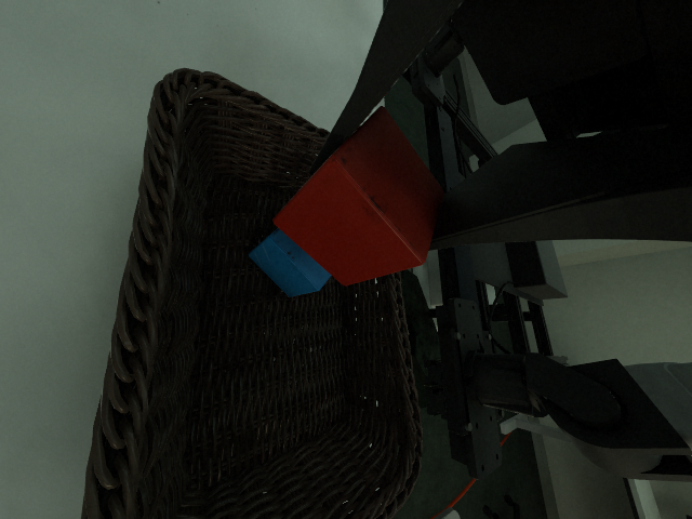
Query: Tell me the distance from the camera to the spot at <327, 268>.
Result: The camera is 0.111 m from the spot at <327, 268>.
Query: Tell me the distance from the camera to the spot at <441, 502>.
Result: The camera is 1.302 m from the spot at <441, 502>.
Query: Tell me the distance from the camera to the red cube seen at <356, 220>.
Result: The camera is 0.078 m from the red cube seen at <356, 220>.
Query: Tell me the distance from the camera to the dark brown wicker basket seen at <157, 451>.
Result: The camera is 0.101 m from the dark brown wicker basket seen at <157, 451>.
Query: Tell me the distance from the camera to the spot at <138, 34>.
Result: The camera is 0.213 m from the spot at <138, 34>.
Query: Tell me the distance from the camera to the spot at <10, 293>.
Result: The camera is 0.135 m from the spot at <10, 293>.
Query: Taking depth into account, what's the distance between the red cube seen at <356, 220> and the dark brown wicker basket seen at <157, 451>?
Result: The distance is about 0.138 m.
